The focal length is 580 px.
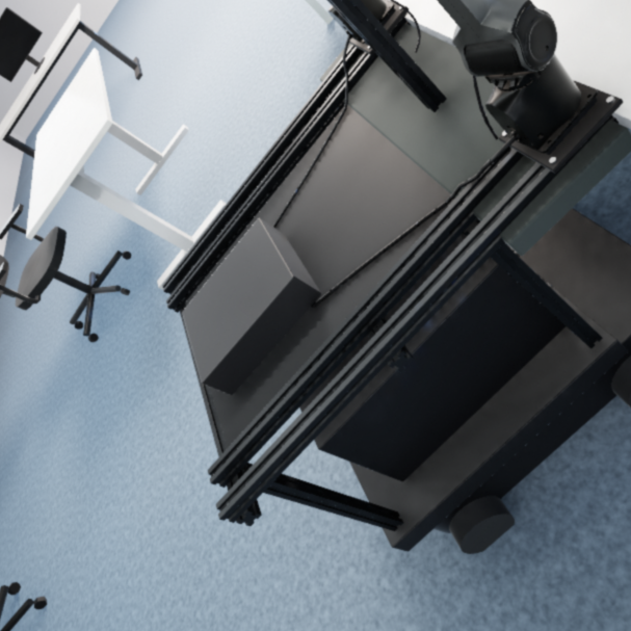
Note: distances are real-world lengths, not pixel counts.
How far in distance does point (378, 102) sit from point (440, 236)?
0.425m

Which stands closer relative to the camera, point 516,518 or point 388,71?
point 388,71

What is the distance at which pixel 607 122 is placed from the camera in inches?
28.74

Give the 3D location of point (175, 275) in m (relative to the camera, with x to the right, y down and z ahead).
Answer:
(-0.342, -0.097, 1.420)

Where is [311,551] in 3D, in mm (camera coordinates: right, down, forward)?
(-12, 701, 1732)

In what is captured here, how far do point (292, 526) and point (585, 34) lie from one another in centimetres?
153.5

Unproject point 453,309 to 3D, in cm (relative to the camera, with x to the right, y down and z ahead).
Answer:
(25.2, -1.2, 105.6)

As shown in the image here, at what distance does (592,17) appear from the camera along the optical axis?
80.6cm

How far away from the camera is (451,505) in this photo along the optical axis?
1252 mm

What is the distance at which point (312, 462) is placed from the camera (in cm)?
188.2

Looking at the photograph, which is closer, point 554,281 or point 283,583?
point 554,281

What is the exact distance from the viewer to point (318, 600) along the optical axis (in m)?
1.640

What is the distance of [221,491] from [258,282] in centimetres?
133.7

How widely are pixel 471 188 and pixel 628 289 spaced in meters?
0.570

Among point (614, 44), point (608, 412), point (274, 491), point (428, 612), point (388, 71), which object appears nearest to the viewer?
point (614, 44)

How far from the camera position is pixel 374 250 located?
960 millimetres

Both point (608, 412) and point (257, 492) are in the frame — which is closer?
point (257, 492)

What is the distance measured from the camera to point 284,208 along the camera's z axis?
1215mm

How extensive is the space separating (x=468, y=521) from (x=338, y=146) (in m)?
0.861

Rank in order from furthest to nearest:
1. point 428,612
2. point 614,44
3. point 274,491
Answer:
1. point 428,612
2. point 274,491
3. point 614,44

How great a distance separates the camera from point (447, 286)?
0.794m

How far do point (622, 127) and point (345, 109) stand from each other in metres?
0.619

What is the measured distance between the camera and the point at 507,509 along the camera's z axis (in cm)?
132.2
